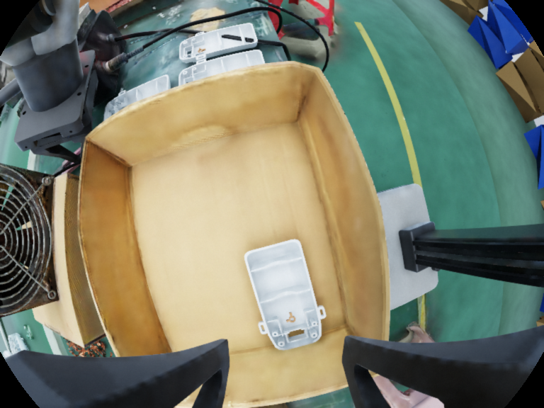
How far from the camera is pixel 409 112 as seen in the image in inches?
38.24

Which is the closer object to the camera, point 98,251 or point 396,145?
point 98,251

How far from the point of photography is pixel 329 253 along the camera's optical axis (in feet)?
0.541

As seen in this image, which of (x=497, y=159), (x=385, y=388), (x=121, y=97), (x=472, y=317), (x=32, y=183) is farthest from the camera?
(x=497, y=159)

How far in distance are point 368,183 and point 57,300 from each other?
0.277 meters

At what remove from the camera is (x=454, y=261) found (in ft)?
1.383

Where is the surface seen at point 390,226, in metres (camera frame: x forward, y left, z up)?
(0.704, -0.440, -0.083)

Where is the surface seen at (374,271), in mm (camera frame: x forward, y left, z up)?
(109, -59, -39)

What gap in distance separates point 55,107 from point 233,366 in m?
0.247

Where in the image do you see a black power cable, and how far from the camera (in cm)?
(131,35), 17.9 cm

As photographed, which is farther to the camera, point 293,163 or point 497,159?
point 497,159

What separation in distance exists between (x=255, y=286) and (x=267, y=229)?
4.6cm

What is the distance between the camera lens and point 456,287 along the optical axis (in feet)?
2.774

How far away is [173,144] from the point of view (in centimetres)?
16.8

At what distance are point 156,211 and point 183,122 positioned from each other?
0.081 m

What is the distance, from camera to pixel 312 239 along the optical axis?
16.7 cm

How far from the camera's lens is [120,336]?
105mm

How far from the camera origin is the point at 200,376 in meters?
0.041
